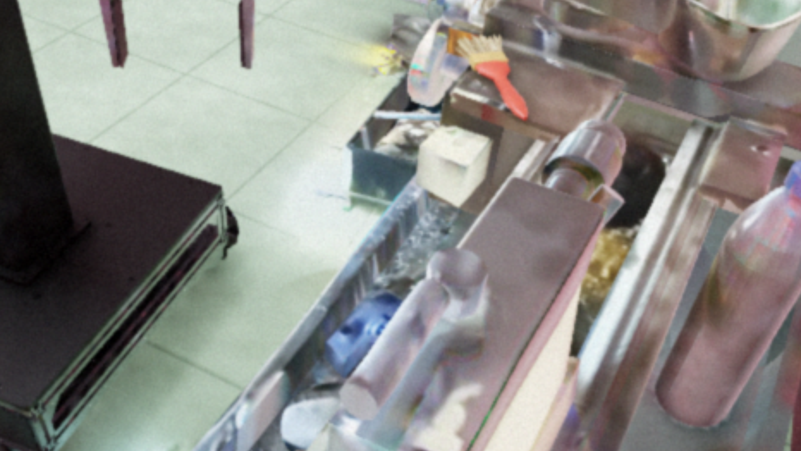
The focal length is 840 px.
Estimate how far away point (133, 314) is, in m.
1.442
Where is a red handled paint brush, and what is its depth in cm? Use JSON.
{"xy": [490, 57], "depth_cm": 85.6}
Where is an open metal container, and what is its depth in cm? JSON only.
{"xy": [731, 47], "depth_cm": 78.0}
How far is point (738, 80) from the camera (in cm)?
81.2
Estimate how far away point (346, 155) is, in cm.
184.4
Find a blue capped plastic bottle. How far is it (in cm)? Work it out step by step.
Position in the image: (746, 312)
Edges: (703, 282), (780, 328)
Span in the image = √((780 − 703)² + (328 − 282)²) = 90 px
Actual span ≈ 7.6 cm
Distance from the camera = focal length × actual span ÷ span in the image = 840 × 7.6 ÷ 90 = 70.9 cm
